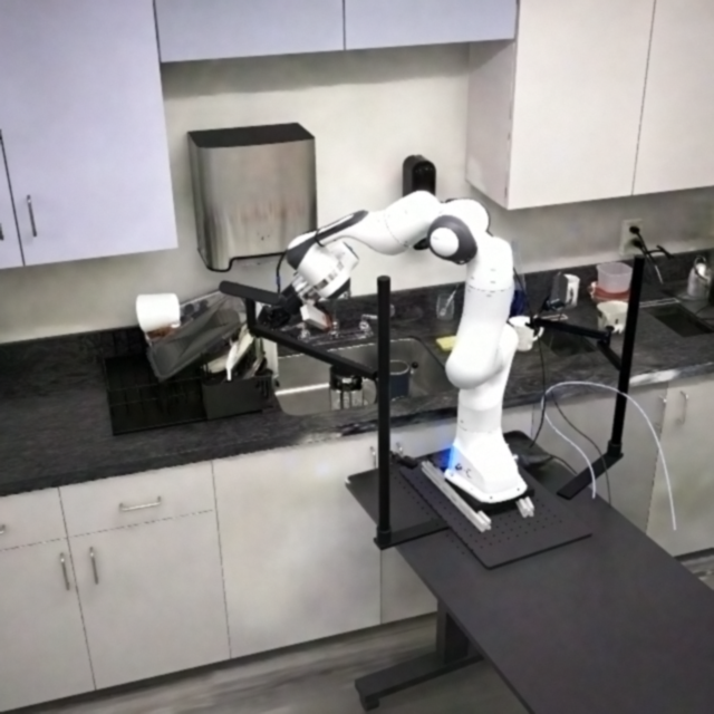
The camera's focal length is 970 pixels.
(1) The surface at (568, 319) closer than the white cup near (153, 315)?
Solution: nope
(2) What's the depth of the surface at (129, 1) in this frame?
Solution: 232 cm
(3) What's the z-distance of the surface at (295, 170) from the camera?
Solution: 273 cm
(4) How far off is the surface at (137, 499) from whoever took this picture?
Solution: 259 cm
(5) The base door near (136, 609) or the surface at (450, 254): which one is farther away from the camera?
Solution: the base door near (136, 609)
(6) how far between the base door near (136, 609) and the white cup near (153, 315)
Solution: 84 cm
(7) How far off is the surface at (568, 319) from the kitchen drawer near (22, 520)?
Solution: 183 cm
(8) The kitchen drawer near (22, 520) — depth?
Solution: 251 cm
